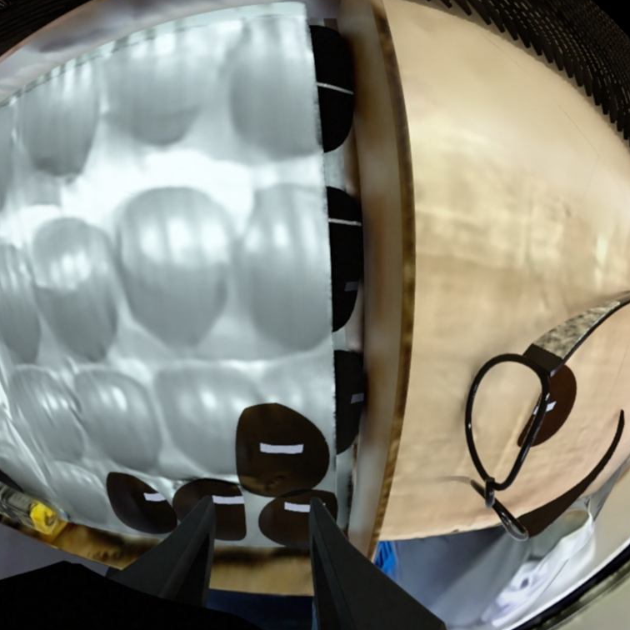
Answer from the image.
Determine the physical width of the brown lens at (293, 442).
4.3 cm
Not the pixel distance, the real one: how far is the brown cardboard tray box at (388, 367) from the brown lens at (293, 442)?
5.9 cm
Work out how far the brown cardboard tray box at (388, 367) is from the camera's viewpoint.
10.3 cm
